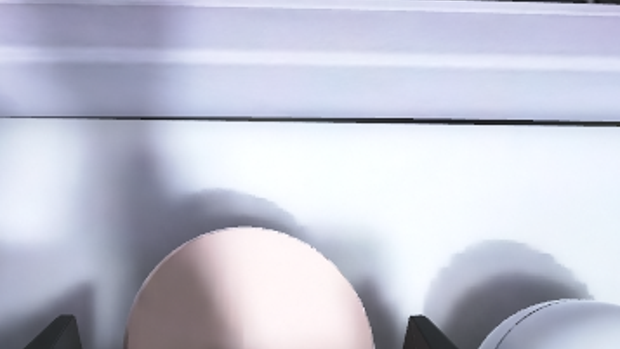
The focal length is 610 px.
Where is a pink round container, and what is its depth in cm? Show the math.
Pixel: (200, 320)
Edge pixels: (125, 333), (371, 333)
Size in the image = 371 - 125 = 246 px
Actual size: about 5.0 cm
Depth = focal length * actual size / size in the image = 610 * 5.0 / 246 = 12.4 cm
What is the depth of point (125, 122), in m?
0.17
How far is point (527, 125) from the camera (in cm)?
17.5
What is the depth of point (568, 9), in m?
0.12
